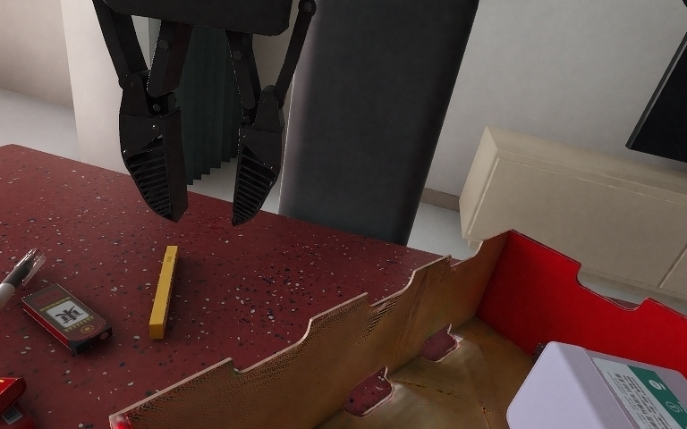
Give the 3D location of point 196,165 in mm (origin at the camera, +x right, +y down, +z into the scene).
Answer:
(-619, -205, 1651)

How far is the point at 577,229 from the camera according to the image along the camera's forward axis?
145.5 centimetres

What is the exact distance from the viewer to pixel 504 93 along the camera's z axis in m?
1.717

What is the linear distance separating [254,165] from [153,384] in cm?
15.2

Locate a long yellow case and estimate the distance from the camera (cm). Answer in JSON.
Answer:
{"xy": [162, 307], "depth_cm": 28.3}

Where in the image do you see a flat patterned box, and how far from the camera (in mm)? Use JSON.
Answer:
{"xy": [73, 313], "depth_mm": 269}

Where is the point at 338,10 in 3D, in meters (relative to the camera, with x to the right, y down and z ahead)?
(-0.005, -0.204, 0.393)

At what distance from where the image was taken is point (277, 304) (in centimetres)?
33.1

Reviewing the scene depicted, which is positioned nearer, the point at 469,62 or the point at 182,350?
the point at 182,350

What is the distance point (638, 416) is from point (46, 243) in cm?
44.0

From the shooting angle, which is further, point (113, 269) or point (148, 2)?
point (113, 269)

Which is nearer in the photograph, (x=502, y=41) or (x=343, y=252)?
(x=343, y=252)

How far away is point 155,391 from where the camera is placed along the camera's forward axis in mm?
242

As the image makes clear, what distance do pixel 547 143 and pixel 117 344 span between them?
1.769 meters

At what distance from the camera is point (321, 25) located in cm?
40.1

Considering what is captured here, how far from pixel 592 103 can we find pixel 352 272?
1.723m

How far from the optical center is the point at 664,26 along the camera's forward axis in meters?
1.497

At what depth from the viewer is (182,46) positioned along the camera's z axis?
0.656 ft

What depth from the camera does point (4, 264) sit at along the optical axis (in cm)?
31.4
